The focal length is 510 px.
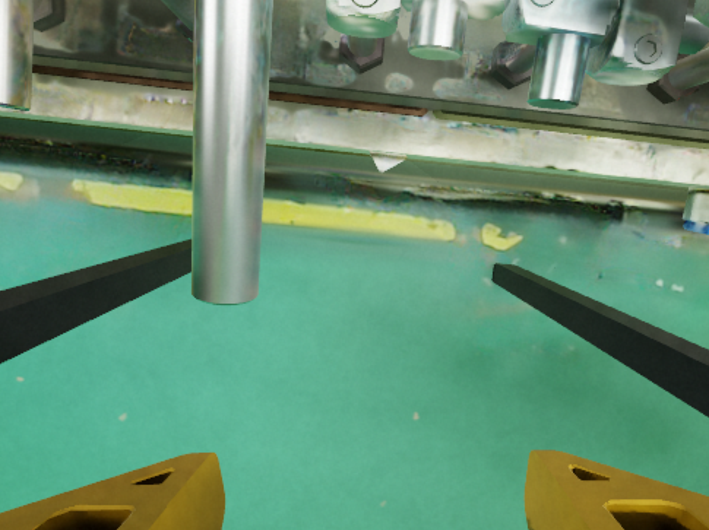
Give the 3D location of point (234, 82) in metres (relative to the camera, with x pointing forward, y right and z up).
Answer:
(0.168, -0.038, 0.058)

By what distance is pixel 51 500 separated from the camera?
7.4 cm

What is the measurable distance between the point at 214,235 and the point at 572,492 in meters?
0.142

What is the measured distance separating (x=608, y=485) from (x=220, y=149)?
0.147 meters

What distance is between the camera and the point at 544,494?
0.264ft

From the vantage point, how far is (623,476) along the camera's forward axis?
7.5 cm

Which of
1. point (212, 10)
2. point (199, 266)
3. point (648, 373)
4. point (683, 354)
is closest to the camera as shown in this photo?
point (212, 10)

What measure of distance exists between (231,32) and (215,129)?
3.0cm

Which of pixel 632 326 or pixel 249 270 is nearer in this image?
pixel 249 270

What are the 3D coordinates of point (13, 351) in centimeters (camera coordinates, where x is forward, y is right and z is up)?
(42.3, -27.4, -7.0)

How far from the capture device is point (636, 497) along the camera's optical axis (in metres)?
0.068

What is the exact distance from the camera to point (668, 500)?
67 millimetres

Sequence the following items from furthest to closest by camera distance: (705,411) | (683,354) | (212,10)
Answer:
1. (683,354)
2. (705,411)
3. (212,10)

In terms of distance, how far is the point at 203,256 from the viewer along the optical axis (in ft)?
0.601

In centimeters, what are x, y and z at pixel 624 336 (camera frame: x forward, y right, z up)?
(55.8, 30.4, -8.1)

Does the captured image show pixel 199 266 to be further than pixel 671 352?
No

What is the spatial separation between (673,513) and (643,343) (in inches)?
20.72

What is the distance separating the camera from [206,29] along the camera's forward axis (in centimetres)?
16.4

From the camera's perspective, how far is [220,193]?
0.578 ft

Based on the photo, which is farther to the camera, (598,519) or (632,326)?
(632,326)

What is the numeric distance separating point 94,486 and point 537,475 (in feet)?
0.232

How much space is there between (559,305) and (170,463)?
2.412ft

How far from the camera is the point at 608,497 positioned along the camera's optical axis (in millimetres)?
69
